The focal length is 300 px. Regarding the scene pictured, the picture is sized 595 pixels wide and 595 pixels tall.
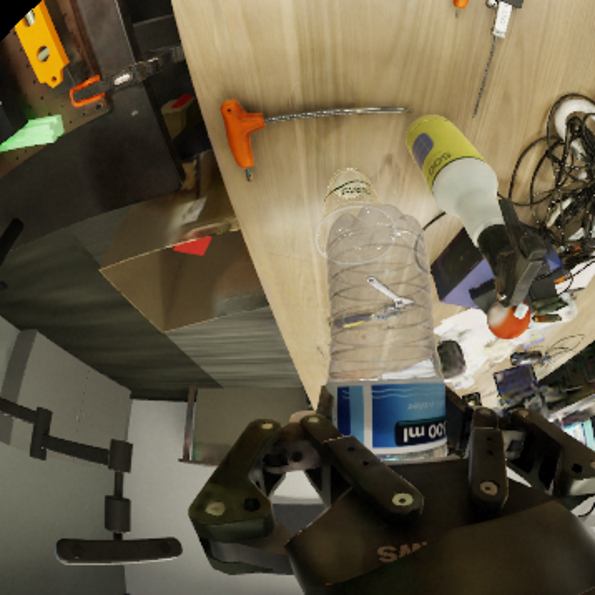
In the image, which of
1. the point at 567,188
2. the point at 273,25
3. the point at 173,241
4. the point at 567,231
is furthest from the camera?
the point at 173,241

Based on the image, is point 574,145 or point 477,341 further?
point 477,341

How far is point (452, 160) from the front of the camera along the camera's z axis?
0.234 m

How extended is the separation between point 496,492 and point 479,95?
15.41 inches

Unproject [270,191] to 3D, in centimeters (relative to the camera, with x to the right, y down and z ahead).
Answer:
(-4.1, -15.1, 41.5)

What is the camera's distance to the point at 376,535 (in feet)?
0.178

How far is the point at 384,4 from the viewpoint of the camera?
19.4 cm

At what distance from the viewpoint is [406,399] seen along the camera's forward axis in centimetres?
12.0

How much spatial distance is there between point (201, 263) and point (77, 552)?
119.3 cm

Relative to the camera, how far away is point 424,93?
0.903 feet

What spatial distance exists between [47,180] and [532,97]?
0.670 metres

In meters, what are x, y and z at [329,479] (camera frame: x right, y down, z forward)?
(0.010, 0.061, 0.088)

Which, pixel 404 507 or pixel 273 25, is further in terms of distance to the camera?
pixel 273 25

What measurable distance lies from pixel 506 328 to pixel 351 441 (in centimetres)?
43.7

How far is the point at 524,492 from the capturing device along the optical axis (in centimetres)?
5.8

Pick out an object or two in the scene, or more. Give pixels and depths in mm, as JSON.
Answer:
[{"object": "spray bottle", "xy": [441, 147], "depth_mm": 251}, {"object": "clear plastic bottle", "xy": [368, 286], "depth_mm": 145}]

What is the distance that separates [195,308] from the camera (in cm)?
114.1

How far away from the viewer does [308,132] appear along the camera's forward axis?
13.21 inches
